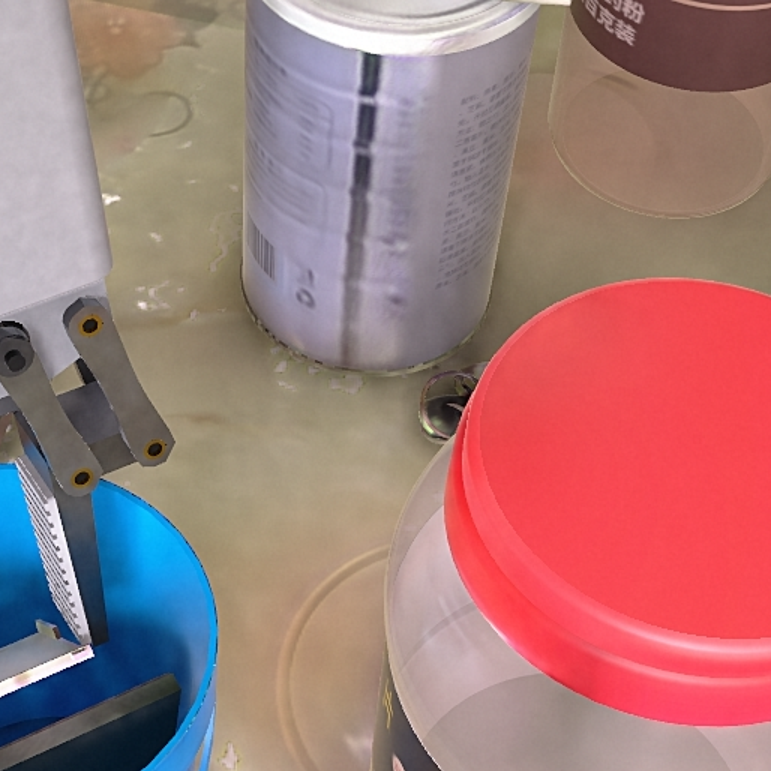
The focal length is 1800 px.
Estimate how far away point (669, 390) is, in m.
0.444
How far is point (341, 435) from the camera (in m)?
0.683
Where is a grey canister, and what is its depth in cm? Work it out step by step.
Position in the image: (389, 234)
Opposite edges: (243, 186), (506, 193)
Size in the image = sqrt((506 - 243)^2 + (193 - 186)^2) = 263 px
Real size: about 9.6 cm
Distance from the camera = focal length * real size / size in the image = 1800 * 9.6 / 263 = 65.7 cm
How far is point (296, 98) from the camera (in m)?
0.599
